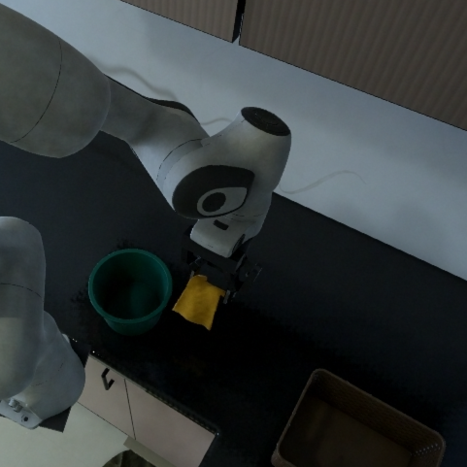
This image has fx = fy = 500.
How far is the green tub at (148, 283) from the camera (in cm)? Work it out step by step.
Physical size ≈ 16.6 cm
Edge pixels: (109, 326), (148, 252)
Apparent size = √((148 − 109)² + (326 − 252)²) = 84 px
Depth = focal length × physical size / apparent size = 500 × 16.6 / 84 = 98.8 cm
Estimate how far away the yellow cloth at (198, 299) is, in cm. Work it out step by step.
Physical size ≈ 6.7 cm
Edge pixels: (183, 290), (216, 309)
Apparent size = √((216 − 183)² + (309 − 290)²) = 38 px
Depth = focal length × physical size / apparent size = 500 × 6.7 / 38 = 88.2 cm
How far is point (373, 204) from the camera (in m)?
1.084
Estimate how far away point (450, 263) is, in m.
1.092
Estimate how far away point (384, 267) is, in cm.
111.6
